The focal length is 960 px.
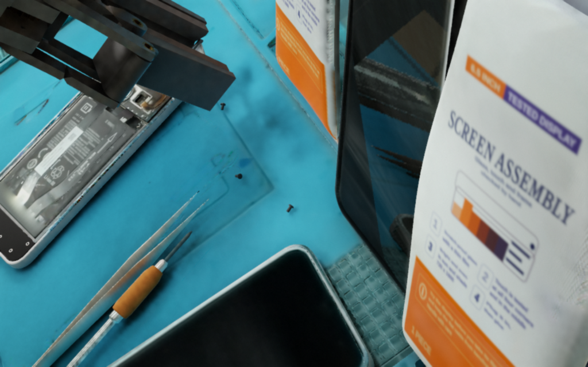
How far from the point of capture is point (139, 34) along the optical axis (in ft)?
1.417

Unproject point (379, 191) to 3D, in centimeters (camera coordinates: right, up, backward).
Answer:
(3.5, -0.3, -39.9)

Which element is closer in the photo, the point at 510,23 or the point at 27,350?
the point at 510,23

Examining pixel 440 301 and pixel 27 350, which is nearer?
pixel 440 301

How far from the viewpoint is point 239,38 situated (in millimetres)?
558

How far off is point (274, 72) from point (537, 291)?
267 millimetres

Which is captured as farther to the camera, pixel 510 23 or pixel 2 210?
pixel 2 210

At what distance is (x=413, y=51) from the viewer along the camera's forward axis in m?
0.338

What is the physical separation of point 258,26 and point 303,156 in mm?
112

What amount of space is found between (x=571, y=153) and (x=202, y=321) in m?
0.220

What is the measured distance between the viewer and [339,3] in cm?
42.3

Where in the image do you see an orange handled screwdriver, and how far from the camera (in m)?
(130,299), 0.464 m

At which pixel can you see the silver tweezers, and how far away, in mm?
(138, 260), 484 mm

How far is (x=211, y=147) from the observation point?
0.515 metres

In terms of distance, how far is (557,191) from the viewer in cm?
27.1

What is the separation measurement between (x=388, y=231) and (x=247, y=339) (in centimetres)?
7.8

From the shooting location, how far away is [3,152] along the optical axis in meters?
0.599

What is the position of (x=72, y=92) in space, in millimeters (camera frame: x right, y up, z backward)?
(-139, 57, -603)

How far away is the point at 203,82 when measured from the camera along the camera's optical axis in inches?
18.53
